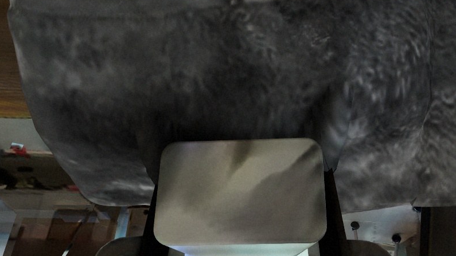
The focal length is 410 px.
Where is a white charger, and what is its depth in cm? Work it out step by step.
Location: (242, 217)
Edges: (156, 201), (325, 196)
Apparent span = √((325 - 156)² + (201 - 196)²) = 169 px
Physical span ≈ 3.7 cm
Depth = focal length · physical span / apparent span = 410 · 3.7 / 169 = 9.0 cm
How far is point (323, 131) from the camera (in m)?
0.118
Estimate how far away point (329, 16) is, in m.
0.127
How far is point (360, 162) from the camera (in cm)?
14.3
